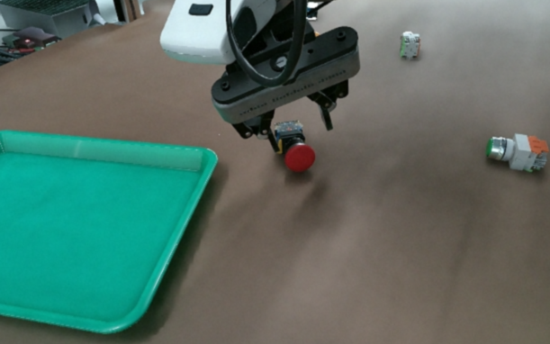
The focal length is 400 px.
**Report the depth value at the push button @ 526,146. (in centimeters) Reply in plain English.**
Looking through the camera, the push button @ 526,146 is about 49 centimetres away.

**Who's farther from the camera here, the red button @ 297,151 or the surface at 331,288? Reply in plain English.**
In terms of distance to the camera, between the red button @ 297,151 and the surface at 331,288 the larger belongs to the red button @ 297,151.

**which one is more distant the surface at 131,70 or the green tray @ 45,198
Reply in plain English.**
When the surface at 131,70 and the green tray @ 45,198 are compared by camera distance, the farther is the surface at 131,70.

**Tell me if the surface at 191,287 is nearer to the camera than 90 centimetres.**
yep

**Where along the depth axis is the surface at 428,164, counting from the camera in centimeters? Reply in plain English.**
Seen from the camera, the surface at 428,164 lies at a depth of 51 centimetres.

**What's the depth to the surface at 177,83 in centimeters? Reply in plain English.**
From where the picture was taken, the surface at 177,83 is about 71 centimetres away.

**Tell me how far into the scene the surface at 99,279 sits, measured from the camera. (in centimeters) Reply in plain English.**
The image puts the surface at 99,279 at a depth of 38 centimetres.

